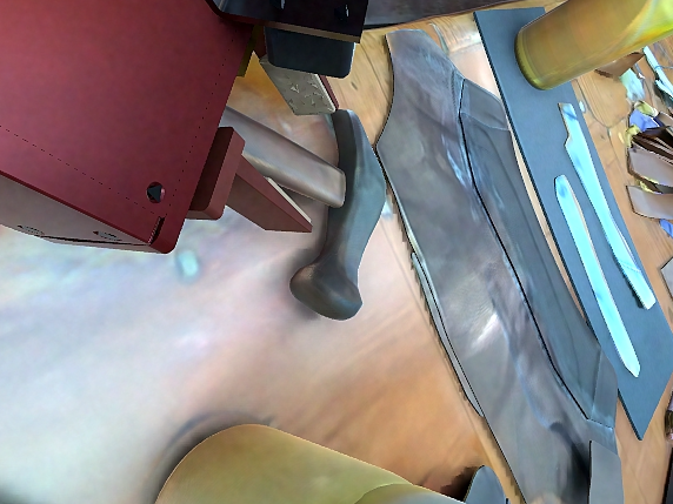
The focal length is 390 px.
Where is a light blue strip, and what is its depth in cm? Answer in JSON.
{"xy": [567, 208], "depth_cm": 34.6}
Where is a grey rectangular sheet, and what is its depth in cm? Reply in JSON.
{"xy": [541, 132], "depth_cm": 35.7}
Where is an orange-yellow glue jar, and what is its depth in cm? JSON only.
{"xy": [542, 51], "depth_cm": 34.0}
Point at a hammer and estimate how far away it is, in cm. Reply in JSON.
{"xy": [337, 188], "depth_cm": 19.7}
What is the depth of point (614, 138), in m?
0.450
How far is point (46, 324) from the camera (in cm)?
13.8
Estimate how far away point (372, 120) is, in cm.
25.0
